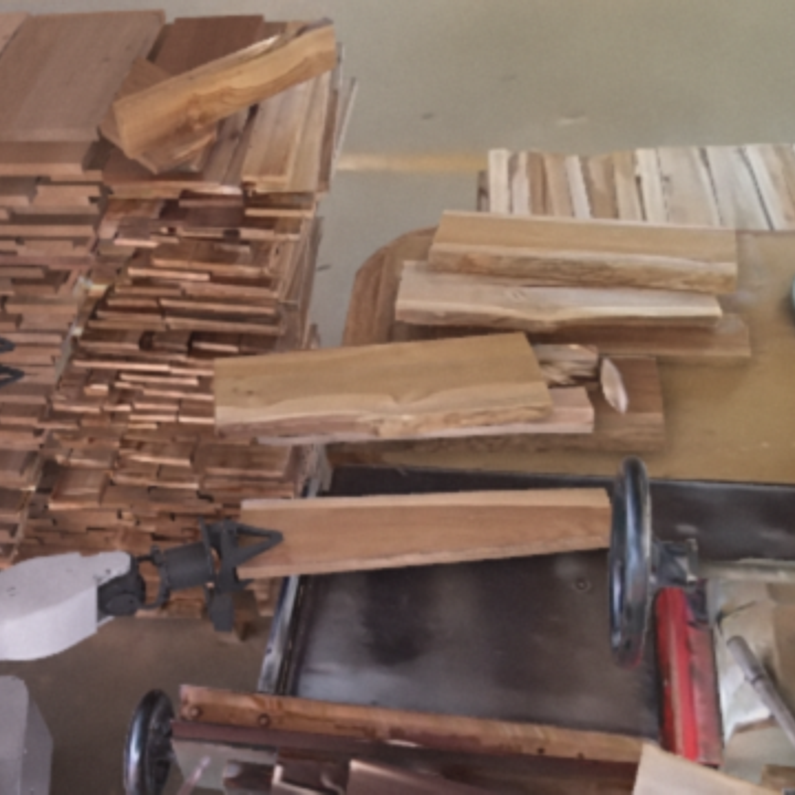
Sanity check: how long is the plank @ 356,394 really? 0.47 m
what depth is the black handwheel @ 641,559 at 1.10 m
Give the depth of the tan plank @ 714,270 relative to the camera. 1.75 m
How far is the plank @ 356,394 from me, looking through this camera? 1.65 m
